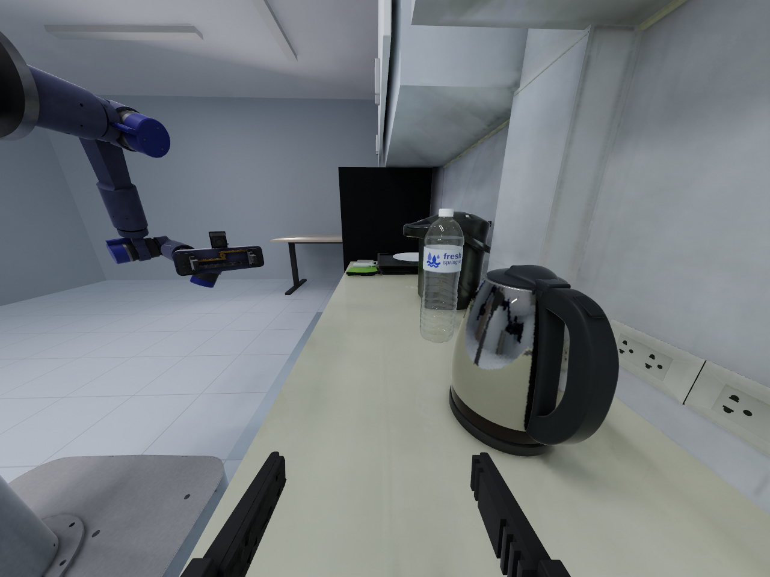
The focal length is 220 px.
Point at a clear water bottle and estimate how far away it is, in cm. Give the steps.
Pixel: (446, 229)
Endpoints: (438, 343), (445, 215)
Size in pixels = √((445 − 438)² + (343 − 215)²) = 128 px
True size ≈ 29.6 cm
Distance = focal length × true size / size in pixels = 220 × 29.6 / 128 = 50.9 cm
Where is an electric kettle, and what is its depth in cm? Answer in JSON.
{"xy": [508, 359], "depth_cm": 26.8}
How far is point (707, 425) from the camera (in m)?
0.285
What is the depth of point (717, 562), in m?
0.207
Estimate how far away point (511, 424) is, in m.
0.283
